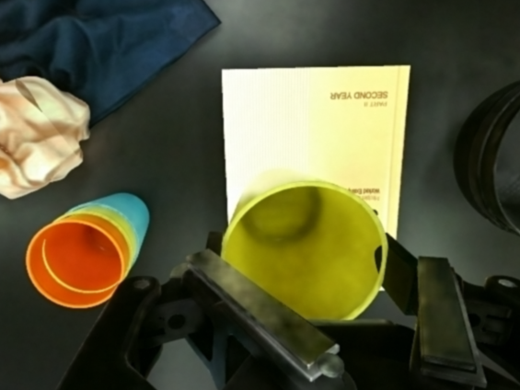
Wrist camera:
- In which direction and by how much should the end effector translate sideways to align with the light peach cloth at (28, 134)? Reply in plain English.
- It's 224mm left.
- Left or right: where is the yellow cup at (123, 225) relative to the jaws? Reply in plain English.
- From what I can see, left.
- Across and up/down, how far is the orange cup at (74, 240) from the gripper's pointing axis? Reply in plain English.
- Go 191mm left and 63mm down.
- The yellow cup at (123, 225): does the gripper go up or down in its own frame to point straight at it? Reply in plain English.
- Shift down.
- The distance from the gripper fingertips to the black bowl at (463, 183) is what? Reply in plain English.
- approx 260mm
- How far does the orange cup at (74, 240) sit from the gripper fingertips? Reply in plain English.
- I estimate 249mm.
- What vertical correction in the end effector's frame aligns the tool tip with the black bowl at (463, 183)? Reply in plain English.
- The gripper should go 12mm down.
